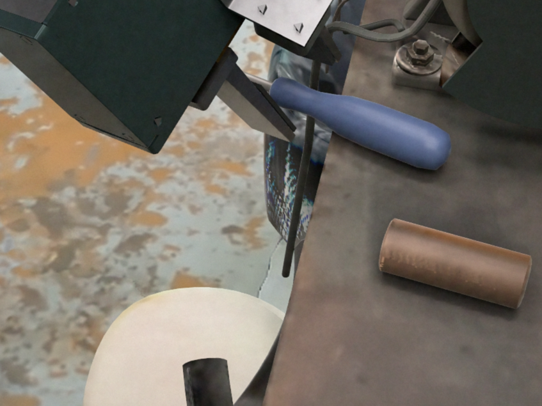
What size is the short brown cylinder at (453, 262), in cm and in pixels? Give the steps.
Real size ≈ 6.0 cm
Edge pixels: (382, 243), (527, 283)
Apparent size = √((527 - 382)² + (283 - 243)²) = 150 px
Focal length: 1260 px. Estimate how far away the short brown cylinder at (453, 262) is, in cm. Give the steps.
Distance from the camera = focal length × real size / apparent size = 1260 × 6.0 / 150 = 50.4 cm
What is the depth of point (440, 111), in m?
0.588
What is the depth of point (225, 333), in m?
1.329
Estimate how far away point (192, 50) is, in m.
0.481
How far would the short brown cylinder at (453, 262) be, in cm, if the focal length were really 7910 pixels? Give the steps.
Distance from the camera = focal length × real size / apparent size = 7910 × 6.0 / 150 = 316.4 cm
